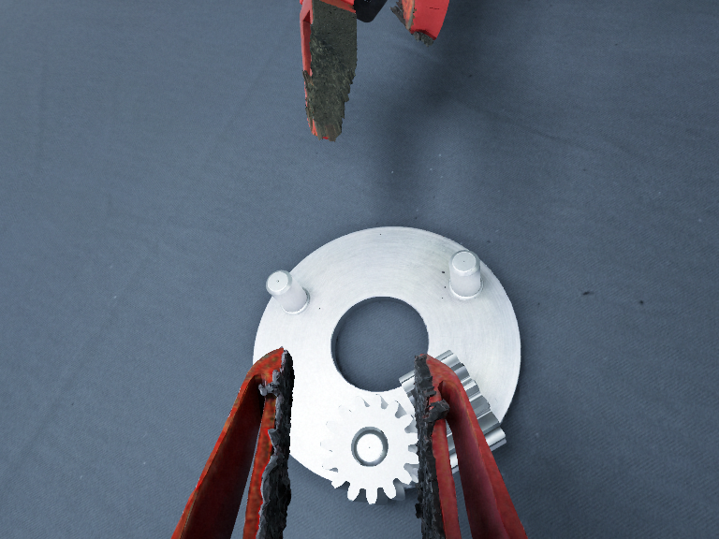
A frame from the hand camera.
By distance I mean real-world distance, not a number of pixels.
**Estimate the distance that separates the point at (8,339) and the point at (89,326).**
approximately 6.1 centimeters

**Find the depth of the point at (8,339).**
approximately 30.5 centimeters

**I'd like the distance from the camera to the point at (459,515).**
approximately 20.1 centimeters

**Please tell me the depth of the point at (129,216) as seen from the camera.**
approximately 33.1 centimeters

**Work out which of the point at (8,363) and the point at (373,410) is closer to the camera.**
the point at (373,410)

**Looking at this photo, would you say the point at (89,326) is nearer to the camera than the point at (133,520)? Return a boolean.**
false

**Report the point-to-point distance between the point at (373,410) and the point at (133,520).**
approximately 14.1 centimeters

